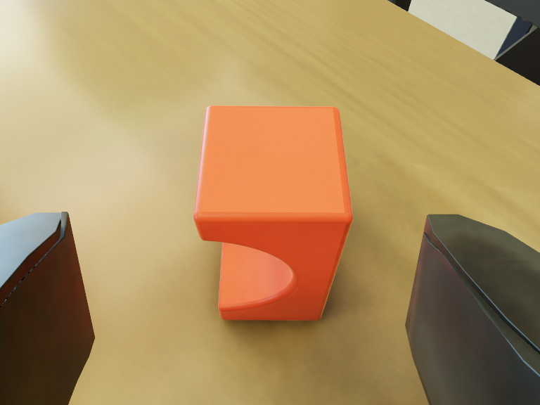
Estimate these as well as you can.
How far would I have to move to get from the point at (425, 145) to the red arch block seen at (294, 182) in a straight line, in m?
That's roughly 0.10 m.
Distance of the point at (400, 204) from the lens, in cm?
That's 15 cm.
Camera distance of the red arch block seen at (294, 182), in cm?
Roughly 8 cm.
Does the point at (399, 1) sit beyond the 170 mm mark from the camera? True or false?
true
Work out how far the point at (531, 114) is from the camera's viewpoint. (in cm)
Close to 18 cm.
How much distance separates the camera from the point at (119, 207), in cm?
It's 15 cm away.
